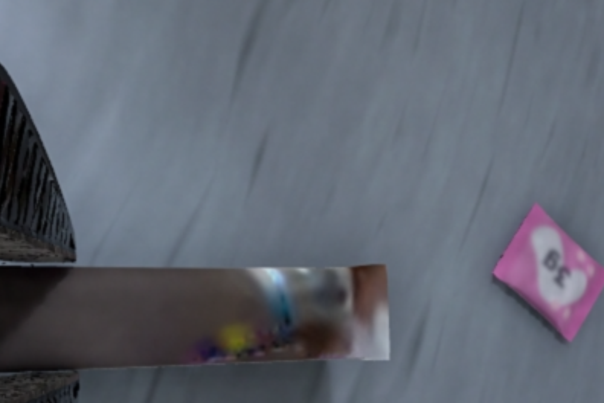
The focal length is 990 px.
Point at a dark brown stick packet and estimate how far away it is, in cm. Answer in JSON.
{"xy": [237, 312], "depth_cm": 20.8}
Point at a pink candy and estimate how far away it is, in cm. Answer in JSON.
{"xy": [566, 278], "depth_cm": 29.2}
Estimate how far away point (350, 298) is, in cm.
22.1
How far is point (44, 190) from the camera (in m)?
0.17
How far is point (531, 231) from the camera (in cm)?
28.9
